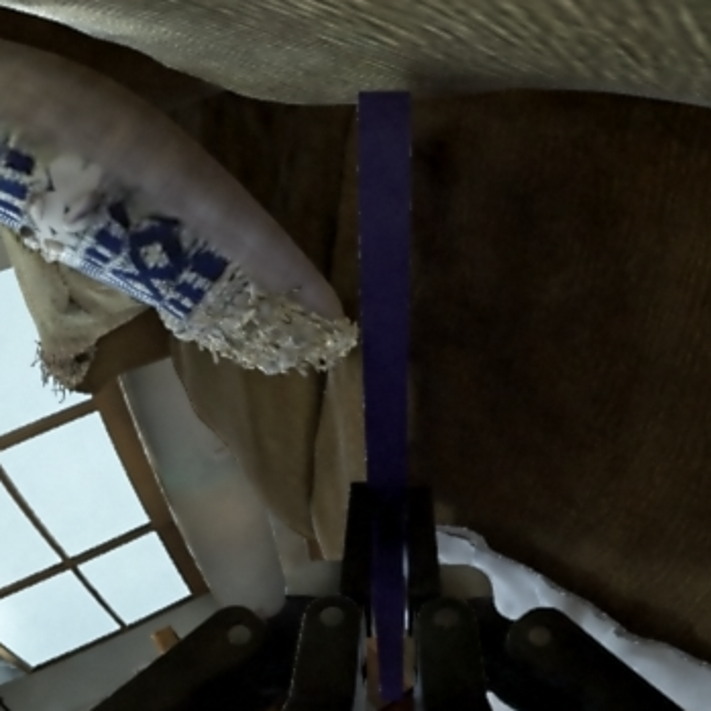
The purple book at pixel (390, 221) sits 9 centimeters from the camera.
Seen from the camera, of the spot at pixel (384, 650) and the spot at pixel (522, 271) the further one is the spot at pixel (522, 271).
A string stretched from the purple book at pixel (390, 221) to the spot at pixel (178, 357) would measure 81 centimeters.
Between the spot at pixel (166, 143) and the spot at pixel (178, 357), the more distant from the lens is the spot at pixel (178, 357).
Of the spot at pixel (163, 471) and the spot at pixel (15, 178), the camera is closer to the spot at pixel (15, 178).
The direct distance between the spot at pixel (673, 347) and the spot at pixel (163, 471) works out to 178 centimeters.
